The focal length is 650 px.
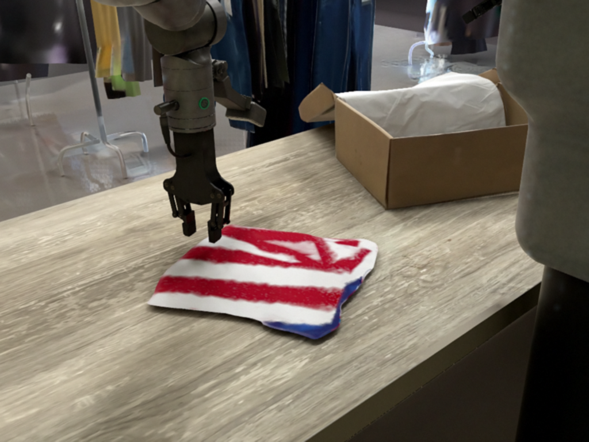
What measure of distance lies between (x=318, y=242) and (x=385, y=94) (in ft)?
1.256

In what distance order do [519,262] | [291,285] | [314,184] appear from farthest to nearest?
[314,184] → [519,262] → [291,285]

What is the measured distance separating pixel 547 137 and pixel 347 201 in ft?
1.440

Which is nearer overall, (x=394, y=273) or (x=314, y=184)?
(x=394, y=273)

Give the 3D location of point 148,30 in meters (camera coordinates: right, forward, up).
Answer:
(-0.158, 0.699, 0.206)

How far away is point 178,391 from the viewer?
0.598 meters

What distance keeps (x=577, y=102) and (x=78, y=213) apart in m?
0.709

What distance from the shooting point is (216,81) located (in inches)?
30.62

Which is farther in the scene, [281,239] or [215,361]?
[281,239]

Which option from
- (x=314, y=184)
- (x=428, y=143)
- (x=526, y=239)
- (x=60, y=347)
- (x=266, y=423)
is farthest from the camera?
(x=314, y=184)

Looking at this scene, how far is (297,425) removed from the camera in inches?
21.89

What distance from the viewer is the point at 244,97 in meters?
0.823

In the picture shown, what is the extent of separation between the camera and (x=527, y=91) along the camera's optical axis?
1.727 feet

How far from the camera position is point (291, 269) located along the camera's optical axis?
2.553 feet

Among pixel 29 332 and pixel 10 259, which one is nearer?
pixel 29 332

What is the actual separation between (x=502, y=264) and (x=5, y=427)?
57.1 cm

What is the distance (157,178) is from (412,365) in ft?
1.965

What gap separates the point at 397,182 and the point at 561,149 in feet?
1.250

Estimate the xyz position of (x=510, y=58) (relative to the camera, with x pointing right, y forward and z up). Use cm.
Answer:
(17.5, 52.4, 13.2)

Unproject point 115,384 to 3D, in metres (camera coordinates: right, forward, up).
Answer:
(-0.169, 0.609, -0.153)

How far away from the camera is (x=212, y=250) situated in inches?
32.50

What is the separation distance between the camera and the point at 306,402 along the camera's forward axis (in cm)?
58.2

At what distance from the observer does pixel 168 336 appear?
0.674 m
